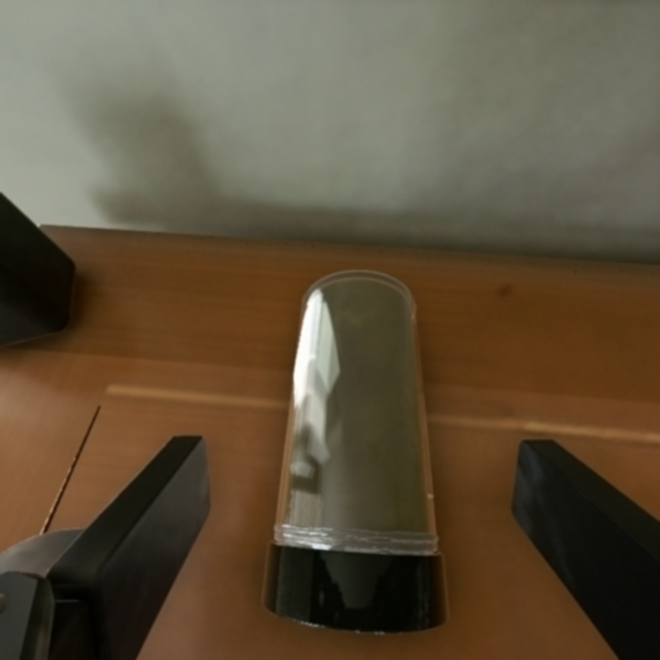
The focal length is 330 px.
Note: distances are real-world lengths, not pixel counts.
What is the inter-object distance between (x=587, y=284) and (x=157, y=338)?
0.663 feet

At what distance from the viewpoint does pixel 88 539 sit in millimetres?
47

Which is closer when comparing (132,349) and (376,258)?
(132,349)

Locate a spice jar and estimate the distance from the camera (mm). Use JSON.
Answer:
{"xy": [364, 350], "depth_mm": 92}

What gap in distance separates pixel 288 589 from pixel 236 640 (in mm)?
47

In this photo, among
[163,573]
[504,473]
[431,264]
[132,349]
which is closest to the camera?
[163,573]

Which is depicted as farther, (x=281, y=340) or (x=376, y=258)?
(x=376, y=258)

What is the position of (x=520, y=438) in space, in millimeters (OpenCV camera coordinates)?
(71, 41, 122)

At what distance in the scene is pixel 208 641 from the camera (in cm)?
9.3

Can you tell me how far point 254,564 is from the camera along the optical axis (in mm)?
103

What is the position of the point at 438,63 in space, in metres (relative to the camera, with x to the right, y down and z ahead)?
(0.043, -0.105, 0.128)

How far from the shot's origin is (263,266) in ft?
0.536

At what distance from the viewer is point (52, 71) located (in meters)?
0.143

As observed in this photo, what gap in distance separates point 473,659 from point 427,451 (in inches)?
2.41

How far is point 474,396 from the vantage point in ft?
0.426

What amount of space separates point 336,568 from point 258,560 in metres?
0.051

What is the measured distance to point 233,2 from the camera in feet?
0.388

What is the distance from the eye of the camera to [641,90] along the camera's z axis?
0.425 ft
